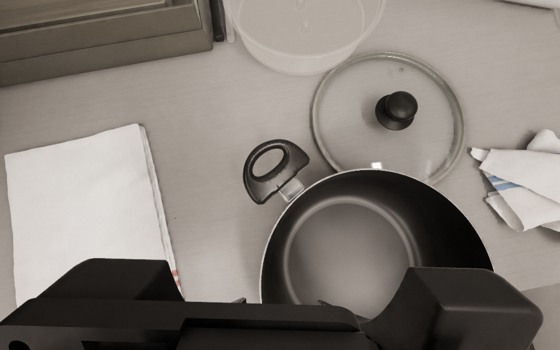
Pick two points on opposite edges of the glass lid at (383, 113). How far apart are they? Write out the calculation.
Real size ≈ 24.5 cm
Edge pixels: (313, 104), (466, 125)
Size in pixels = √((466 - 313)² + (125 - 104)²) = 154 px
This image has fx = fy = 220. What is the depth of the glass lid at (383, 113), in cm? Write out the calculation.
Depth = focal length × real size / size in pixels = 220 × 24.5 / 154 = 35.0 cm
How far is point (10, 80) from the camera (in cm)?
37.4
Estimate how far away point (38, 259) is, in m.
0.32
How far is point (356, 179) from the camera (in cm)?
30.5
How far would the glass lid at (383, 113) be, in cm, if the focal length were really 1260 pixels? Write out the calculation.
Depth = focal length × real size / size in pixels = 1260 × 24.5 / 154 = 200.5 cm
